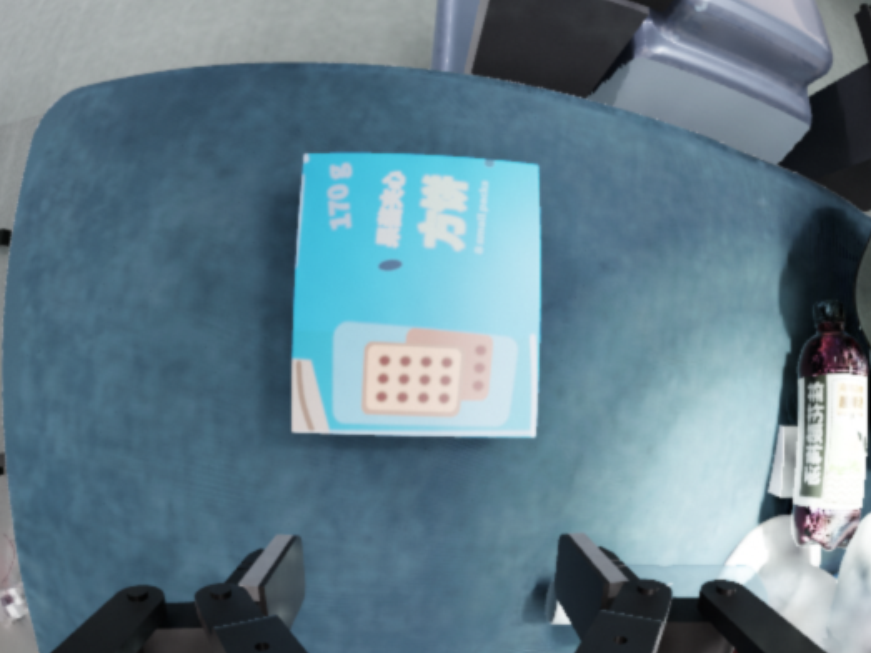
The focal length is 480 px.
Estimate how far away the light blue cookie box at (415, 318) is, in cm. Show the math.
Real size ≈ 16.1 cm
Endpoints: (413, 436), (420, 155)
Apparent size = √((420 − 413)² + (436 − 155)²) = 281 px
Depth = focal length × real size ÷ apparent size = 480 × 16.1 ÷ 281 = 27.5 cm
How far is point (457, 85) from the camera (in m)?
0.296
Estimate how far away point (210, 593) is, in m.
0.089
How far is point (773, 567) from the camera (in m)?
0.308
